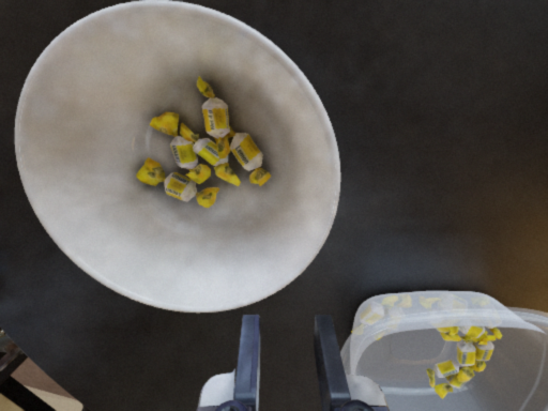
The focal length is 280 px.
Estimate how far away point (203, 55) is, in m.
0.156
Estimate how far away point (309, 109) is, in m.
0.131
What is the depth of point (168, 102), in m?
0.191
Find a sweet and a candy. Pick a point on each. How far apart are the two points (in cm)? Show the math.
Sweet: pixel (445, 371), depth ≈ 26.9 cm
Candy: pixel (258, 177), depth ≈ 19.8 cm
Offset across the image ≈ 25.2 cm
Depth offset = 26.9 - 19.8 = 7.1 cm
Distance = sqrt(offset across the image^2 + depth offset^2) = sqrt(25.2^2 + 7.1^2) = 26.2 cm
